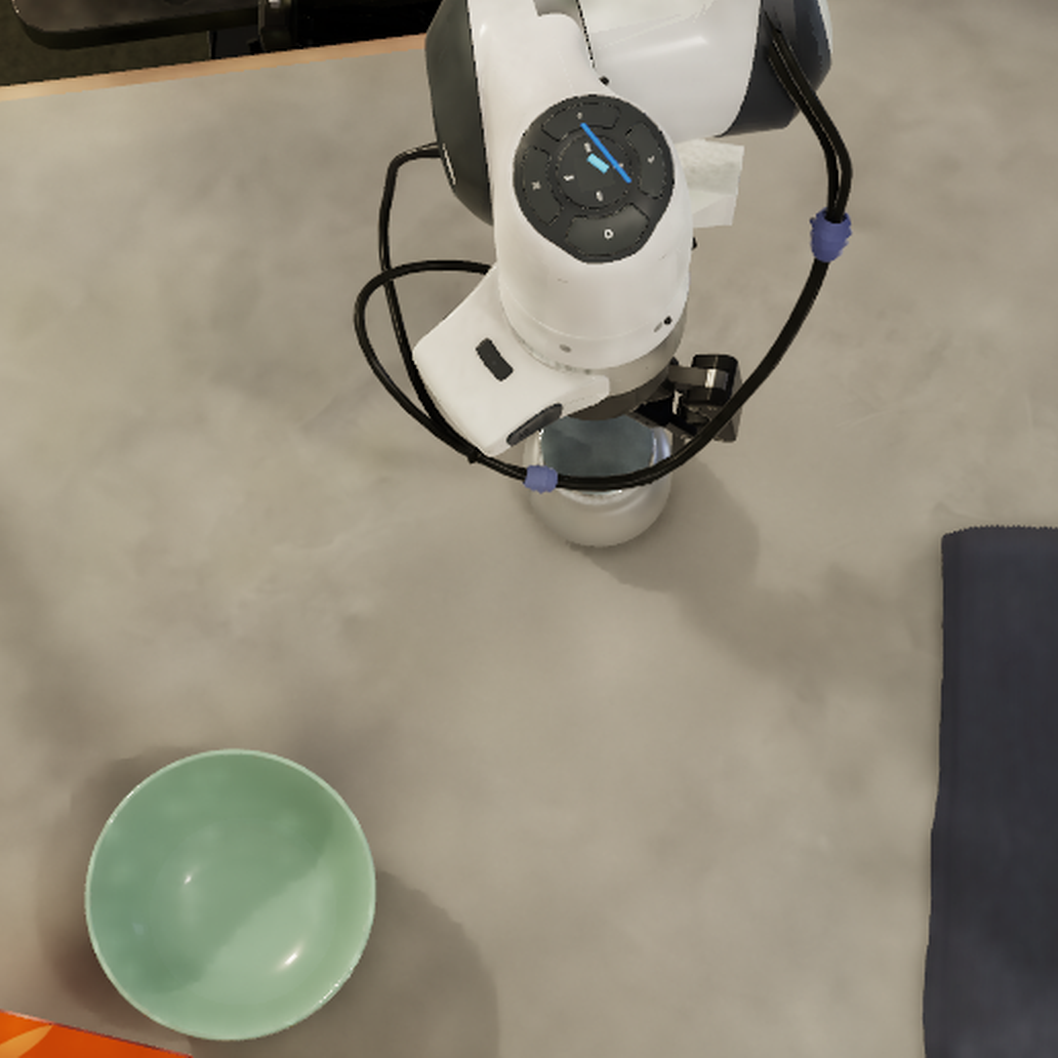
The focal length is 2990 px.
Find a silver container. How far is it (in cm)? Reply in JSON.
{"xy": [568, 521], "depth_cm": 162.8}
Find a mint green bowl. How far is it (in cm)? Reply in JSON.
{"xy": [279, 878], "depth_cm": 161.3}
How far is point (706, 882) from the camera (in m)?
1.603
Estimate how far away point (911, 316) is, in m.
1.692
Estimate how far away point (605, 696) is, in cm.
163.7
